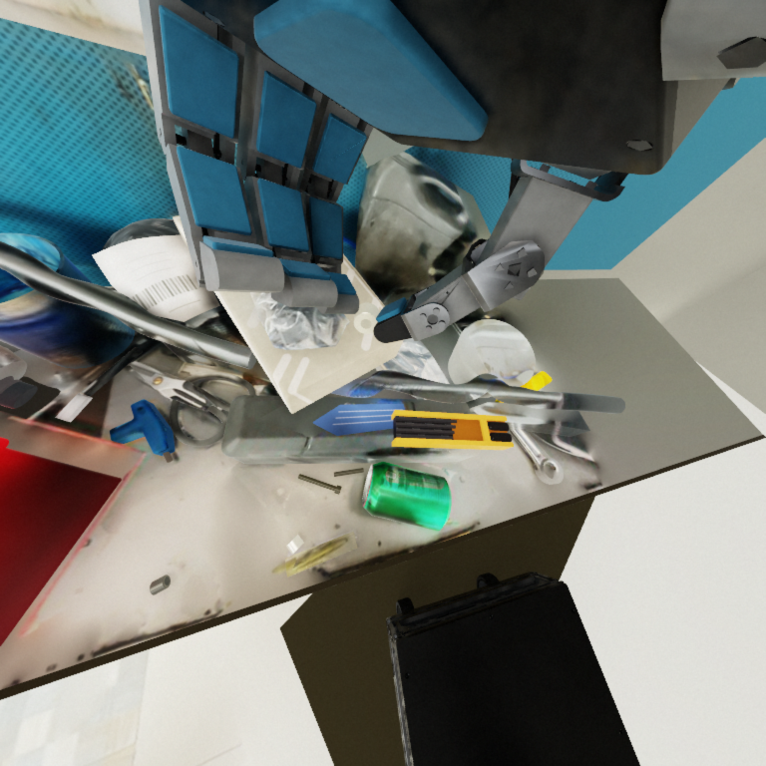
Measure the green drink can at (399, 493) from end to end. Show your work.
True size ~ 10.8 cm
Endpoints: (365, 485), (450, 506)
Size in pixels = sqrt((450 - 365)**2 + (506 - 485)**2) = 88 px
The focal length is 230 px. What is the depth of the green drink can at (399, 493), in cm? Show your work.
Distance from the camera = focal length * true size / size in pixels = 230 * 10.8 / 88 = 28.2 cm
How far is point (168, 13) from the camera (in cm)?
7.4
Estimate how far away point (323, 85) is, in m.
0.075
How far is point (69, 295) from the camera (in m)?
0.231
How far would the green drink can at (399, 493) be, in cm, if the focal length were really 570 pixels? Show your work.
Distance from the camera = focal length * true size / size in pixels = 570 * 10.8 / 88 = 70.0 cm
